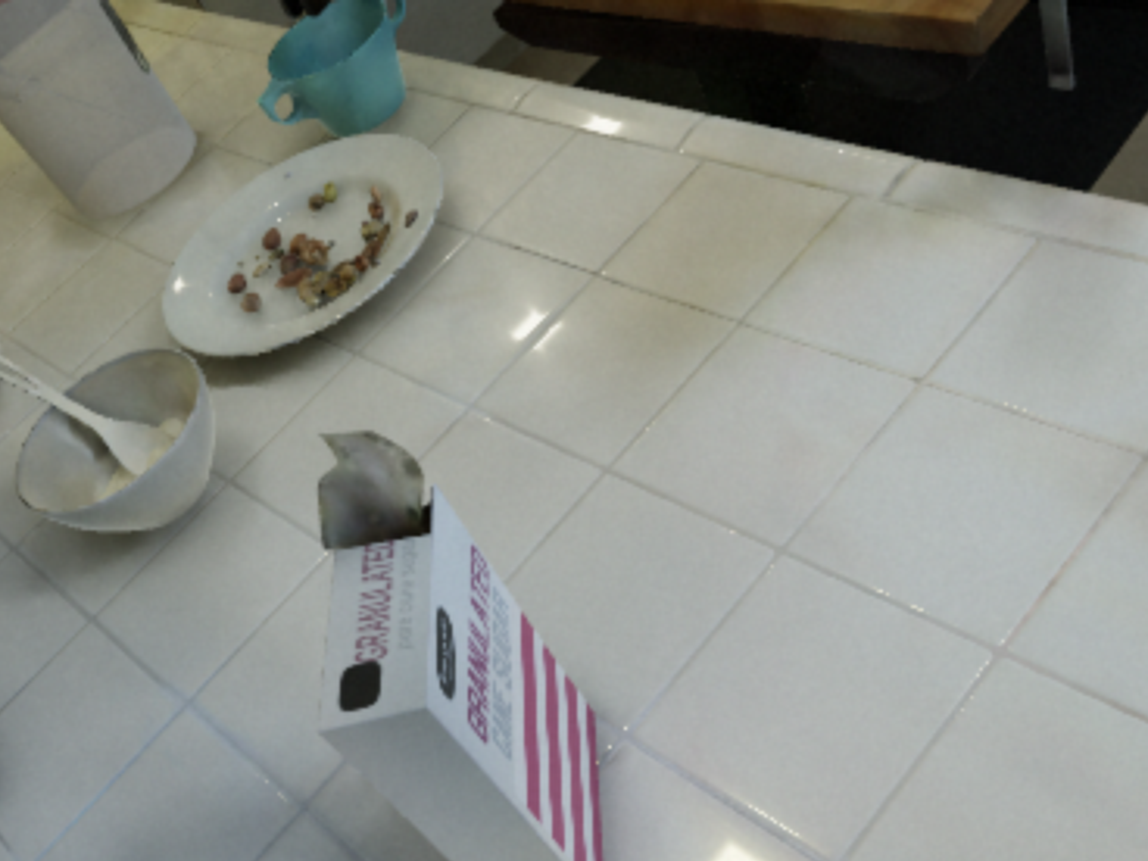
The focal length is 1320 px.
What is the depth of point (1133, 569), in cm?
52.5
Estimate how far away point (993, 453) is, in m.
0.585
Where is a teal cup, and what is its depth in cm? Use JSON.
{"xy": [347, 67], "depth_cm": 92.1}
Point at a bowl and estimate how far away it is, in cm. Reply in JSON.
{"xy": [151, 385], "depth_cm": 80.7}
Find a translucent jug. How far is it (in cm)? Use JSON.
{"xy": [88, 101], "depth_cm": 97.5}
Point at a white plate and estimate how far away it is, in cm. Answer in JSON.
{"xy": [201, 325], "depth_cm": 86.5}
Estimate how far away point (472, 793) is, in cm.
44.4
